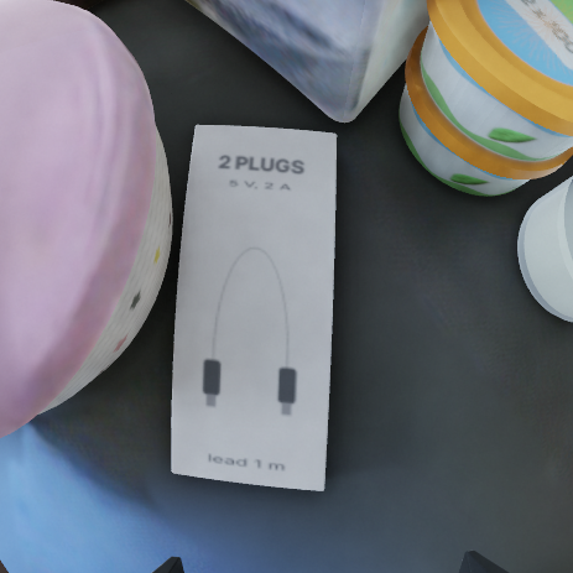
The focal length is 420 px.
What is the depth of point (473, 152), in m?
0.172
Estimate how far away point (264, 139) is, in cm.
20.0
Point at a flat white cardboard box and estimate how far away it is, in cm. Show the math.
Position in the image: (230, 422)
Endpoints: (175, 303), (332, 310)
Size in pixels = √((332 − 175)² + (310 − 303)²) = 157 px
Real size ≈ 7.4 cm
Depth = focal length × real size / size in pixels = 420 × 7.4 / 157 = 19.8 cm
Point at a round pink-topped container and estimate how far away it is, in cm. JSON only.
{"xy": [37, 251], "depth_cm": 10.4}
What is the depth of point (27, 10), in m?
0.107
